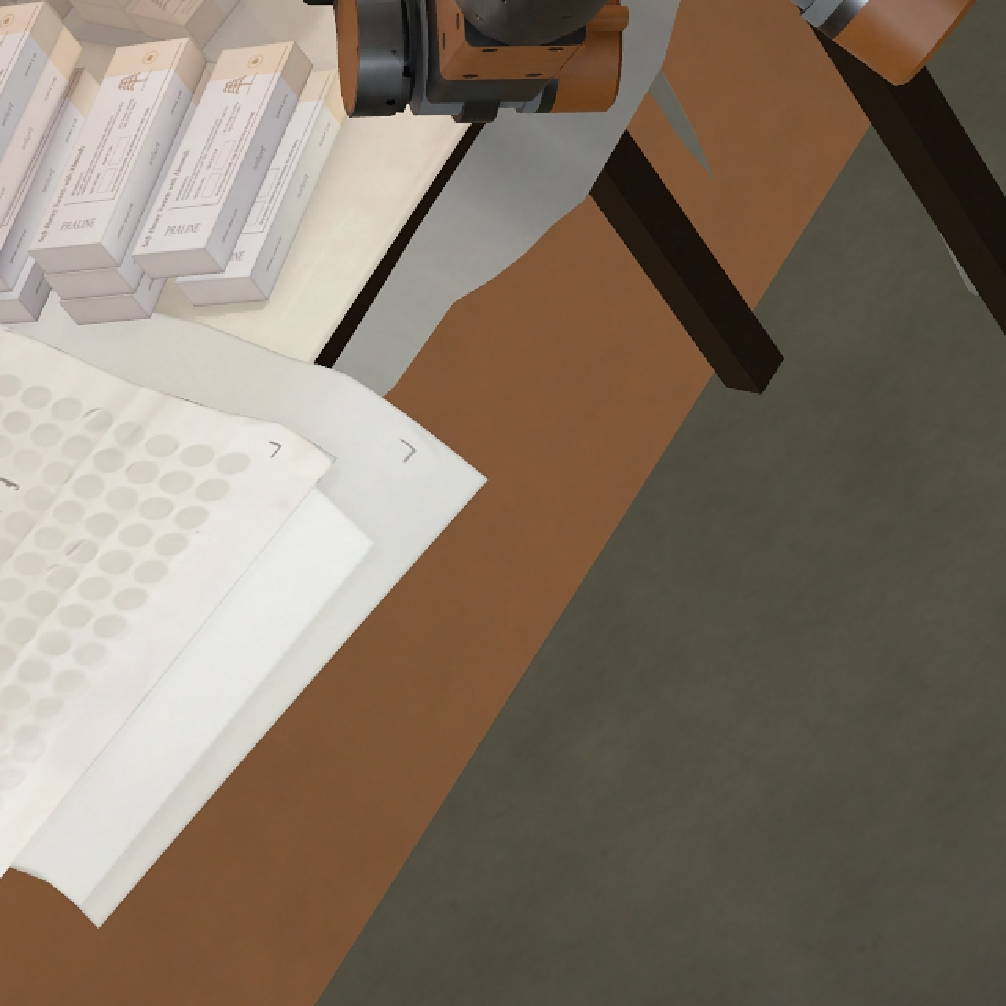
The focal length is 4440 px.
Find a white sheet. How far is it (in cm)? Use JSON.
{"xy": [137, 748], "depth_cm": 228.7}
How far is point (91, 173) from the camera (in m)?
2.49
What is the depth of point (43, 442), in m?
2.46
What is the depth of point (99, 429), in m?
2.44
